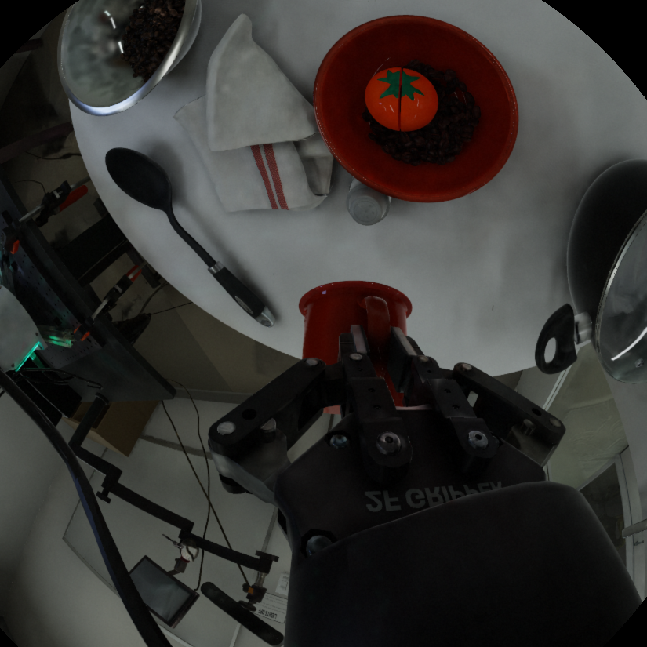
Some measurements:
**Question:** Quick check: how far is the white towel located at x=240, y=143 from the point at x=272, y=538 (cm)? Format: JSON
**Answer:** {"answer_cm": 159.1}

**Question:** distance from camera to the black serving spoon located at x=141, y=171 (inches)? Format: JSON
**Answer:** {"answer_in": 11.3}

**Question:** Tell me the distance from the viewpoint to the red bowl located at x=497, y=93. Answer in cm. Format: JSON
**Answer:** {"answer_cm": 15.1}

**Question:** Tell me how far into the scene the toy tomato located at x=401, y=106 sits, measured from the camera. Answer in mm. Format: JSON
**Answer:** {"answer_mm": 168}

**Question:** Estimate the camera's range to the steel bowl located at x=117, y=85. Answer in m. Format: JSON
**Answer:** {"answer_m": 0.188}

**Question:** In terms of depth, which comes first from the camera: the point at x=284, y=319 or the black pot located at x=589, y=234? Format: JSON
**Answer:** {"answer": "black pot located at x=589, y=234"}

